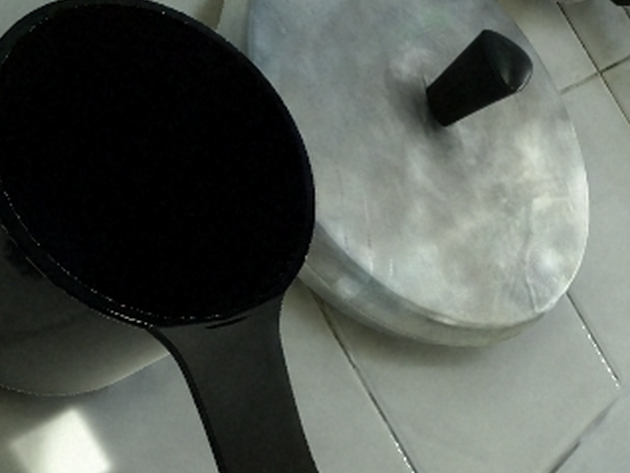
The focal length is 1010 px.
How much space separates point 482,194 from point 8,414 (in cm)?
16.1

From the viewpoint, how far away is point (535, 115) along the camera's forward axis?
0.366 metres

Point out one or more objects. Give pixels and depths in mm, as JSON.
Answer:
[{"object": "black measuring cup", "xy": [22, 212], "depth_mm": 258}]

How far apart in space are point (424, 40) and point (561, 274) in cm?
9.3

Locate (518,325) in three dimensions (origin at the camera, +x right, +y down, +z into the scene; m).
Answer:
(0.065, 0.028, 0.320)

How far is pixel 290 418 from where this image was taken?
0.689 ft

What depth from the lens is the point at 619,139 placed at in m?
0.446

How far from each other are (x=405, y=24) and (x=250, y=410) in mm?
176

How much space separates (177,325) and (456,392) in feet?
0.484

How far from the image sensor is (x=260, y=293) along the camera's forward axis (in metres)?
0.219

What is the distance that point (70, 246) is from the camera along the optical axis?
0.262 m

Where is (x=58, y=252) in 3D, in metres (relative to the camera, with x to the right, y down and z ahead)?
(-0.063, 0.004, 0.259)

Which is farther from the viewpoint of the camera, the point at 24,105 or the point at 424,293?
the point at 424,293

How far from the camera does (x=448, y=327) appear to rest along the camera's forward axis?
303mm

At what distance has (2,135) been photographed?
261 mm

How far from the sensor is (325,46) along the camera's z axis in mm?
311
